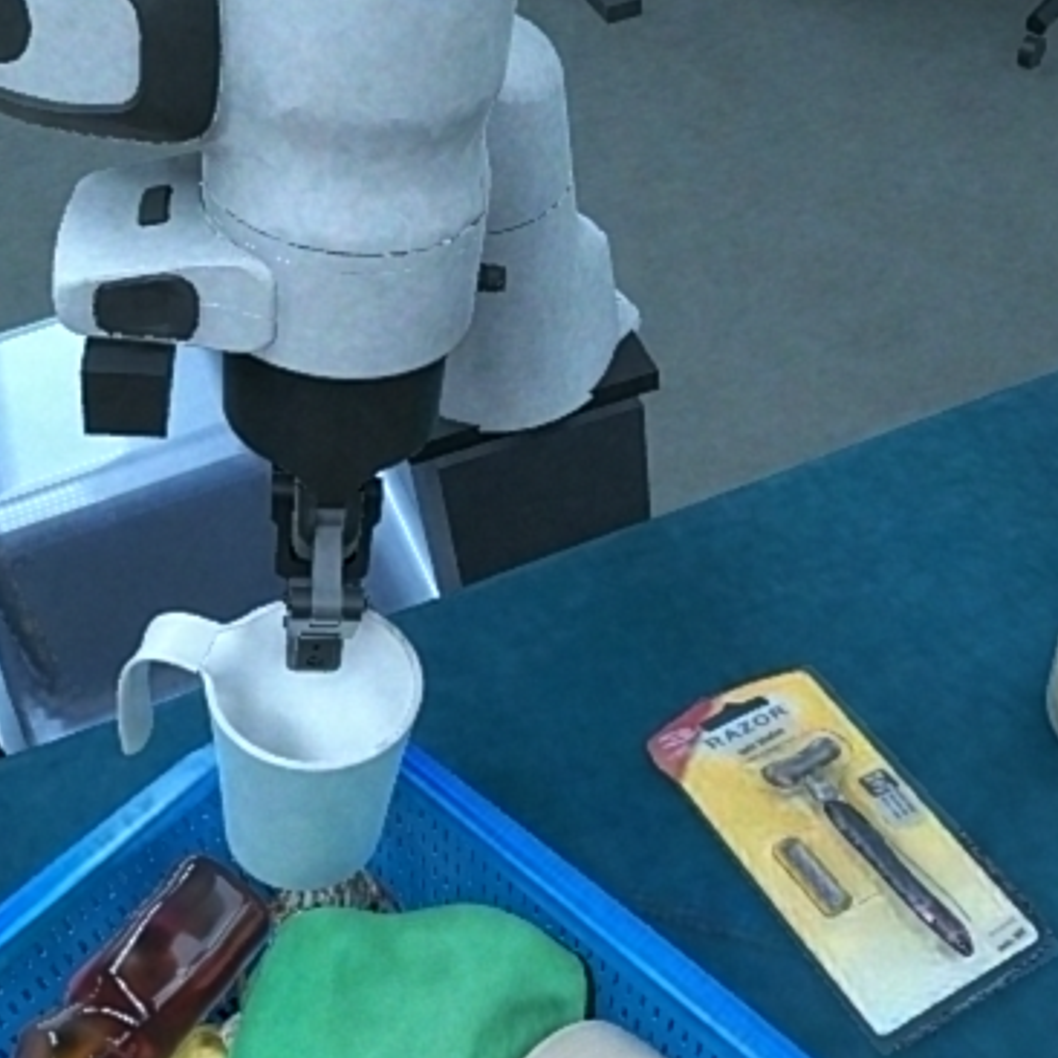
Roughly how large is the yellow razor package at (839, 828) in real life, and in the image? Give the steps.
True size ≈ 20.1 cm
Endpoints: (731, 688), (974, 1003)
Apparent size = √((974 − 731)² + (1003 − 688)²) = 398 px
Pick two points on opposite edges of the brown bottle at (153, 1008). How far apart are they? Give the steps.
True size ≈ 5.0 cm
Endpoints: (97, 956), (187, 1040)
Apparent size = √((187 − 97)² + (1040 − 956)²) = 123 px
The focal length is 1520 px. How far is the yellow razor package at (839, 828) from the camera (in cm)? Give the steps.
Depth = focal length × true size ÷ apparent size = 1520 × 20.1 ÷ 398 = 76.8 cm
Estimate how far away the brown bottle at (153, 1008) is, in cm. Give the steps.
Depth = focal length × true size ÷ apparent size = 1520 × 5.0 ÷ 123 = 61.8 cm
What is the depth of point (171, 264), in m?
0.447
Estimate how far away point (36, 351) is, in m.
1.015
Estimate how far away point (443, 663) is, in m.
0.844
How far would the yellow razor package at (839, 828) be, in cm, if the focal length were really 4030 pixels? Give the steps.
Depth = focal length × true size ÷ apparent size = 4030 × 20.1 ÷ 398 = 203.5 cm
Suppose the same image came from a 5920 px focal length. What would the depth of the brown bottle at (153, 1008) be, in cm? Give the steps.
Depth = focal length × true size ÷ apparent size = 5920 × 5.0 ÷ 123 = 240.7 cm
